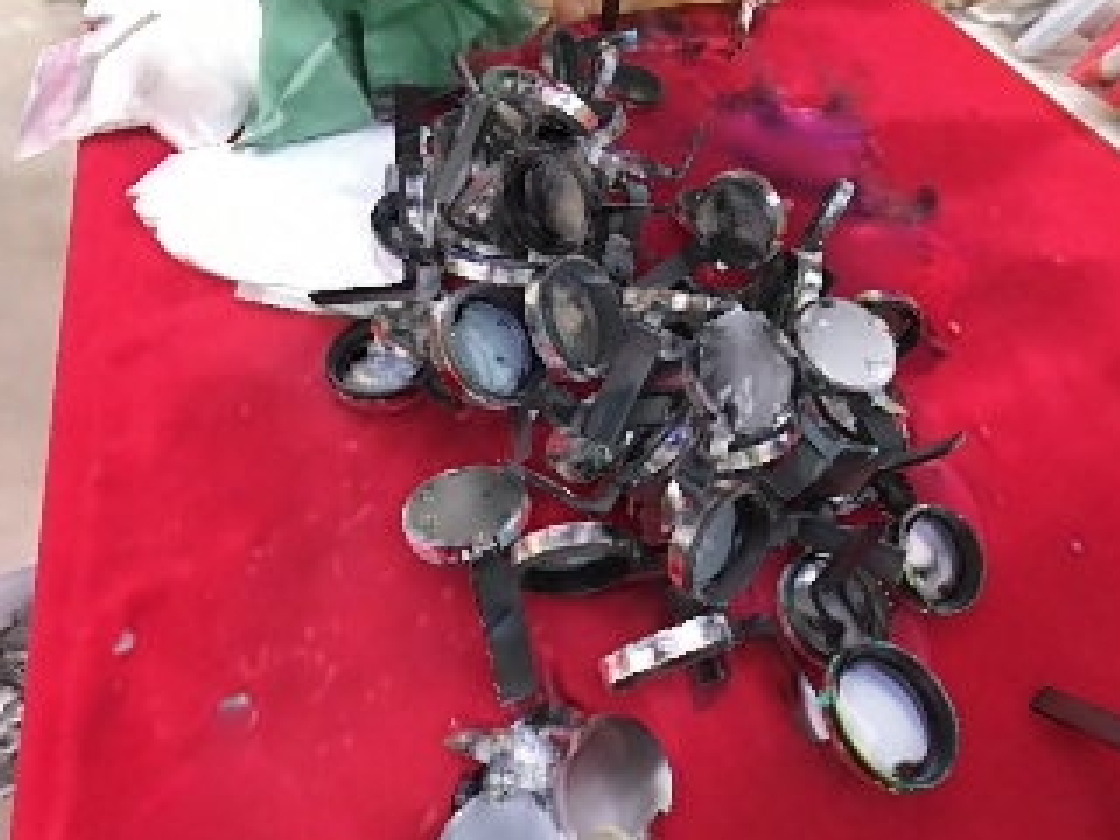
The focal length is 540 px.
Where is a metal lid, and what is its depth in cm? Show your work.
Pixel: (603, 761)
Opposite edges: (553, 786), (664, 758)
Size in the image = √((664 - 553)² + (786 - 758)²) = 114 px
True size ≈ 5.7 cm
Distance = focal length × true size / size in the image = 540 × 5.7 / 114 = 27.0 cm
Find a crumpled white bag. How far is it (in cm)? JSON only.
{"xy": [183, 57], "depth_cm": 45.1}
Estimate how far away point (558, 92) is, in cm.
32.3
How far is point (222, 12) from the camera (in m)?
0.48
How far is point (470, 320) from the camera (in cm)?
29.2
